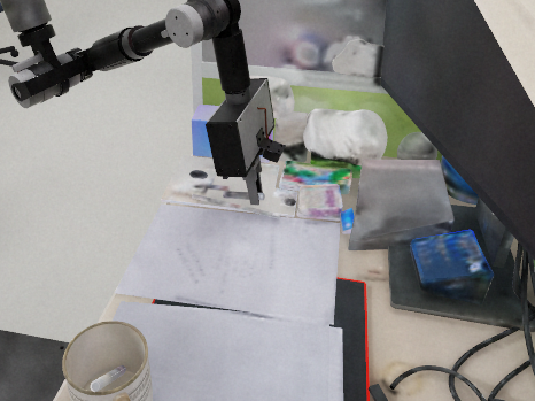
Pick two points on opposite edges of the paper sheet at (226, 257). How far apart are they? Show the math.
Physical size ≈ 29.4 cm
Opposite edges: (139, 245), (336, 274)
Size in pixels = √((336 - 139)² + (274 - 245)²) = 199 px
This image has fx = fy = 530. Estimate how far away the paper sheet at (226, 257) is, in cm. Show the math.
Distance = focal length · physical size / size in pixels = 530 · 29.4 / 199 = 78.3 cm
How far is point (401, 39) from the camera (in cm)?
83.5
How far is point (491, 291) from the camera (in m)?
0.705
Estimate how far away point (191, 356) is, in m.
0.632
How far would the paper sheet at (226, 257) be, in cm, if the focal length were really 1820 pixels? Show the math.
Distance = focal length · physical size / size in pixels = 1820 · 29.4 / 199 = 268.9 cm
